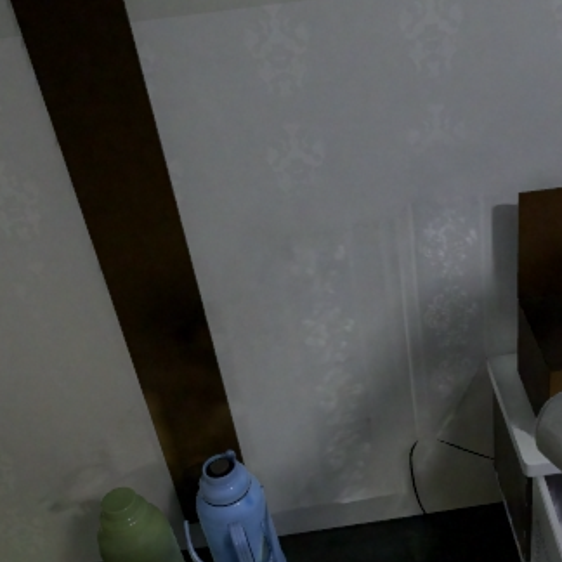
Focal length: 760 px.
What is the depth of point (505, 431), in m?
1.65
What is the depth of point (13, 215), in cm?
141.5
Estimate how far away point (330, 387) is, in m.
1.70
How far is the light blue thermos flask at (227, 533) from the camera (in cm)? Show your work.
Actual size: about 19.0 cm
Opposite edges: (187, 546), (272, 519)
Size in pixels = sqrt((272 - 187)^2 + (546 - 519)^2) = 89 px
Depth = focal length * actual size / size in pixels = 760 * 19.0 / 89 = 162.2 cm
